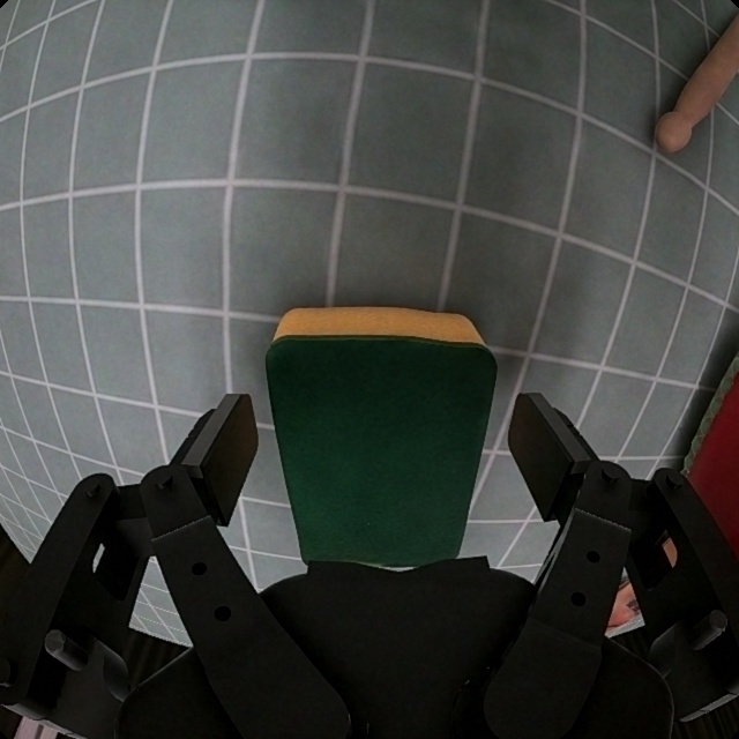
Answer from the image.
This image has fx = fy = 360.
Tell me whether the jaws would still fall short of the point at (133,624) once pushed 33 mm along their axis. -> no
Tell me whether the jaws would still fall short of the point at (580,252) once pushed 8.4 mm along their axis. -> yes
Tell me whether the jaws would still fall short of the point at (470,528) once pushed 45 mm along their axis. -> no
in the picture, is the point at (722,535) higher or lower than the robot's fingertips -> lower
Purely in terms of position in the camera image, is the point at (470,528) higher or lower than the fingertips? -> lower
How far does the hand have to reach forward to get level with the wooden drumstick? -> 7 mm
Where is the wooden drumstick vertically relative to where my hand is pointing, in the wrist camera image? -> up by 109 mm
